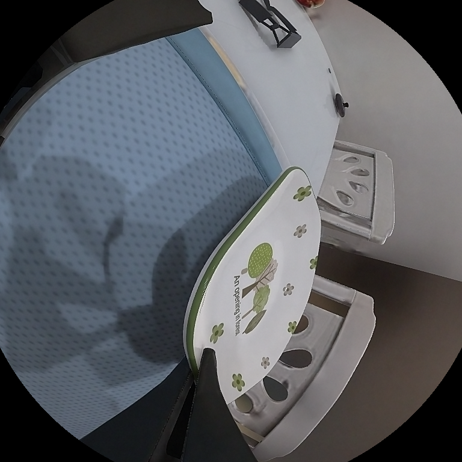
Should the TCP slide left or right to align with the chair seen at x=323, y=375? right
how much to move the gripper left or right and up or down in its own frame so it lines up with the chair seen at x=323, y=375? right 16.4 centimetres, down 18.6 centimetres
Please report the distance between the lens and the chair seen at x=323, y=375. 19.2 centimetres
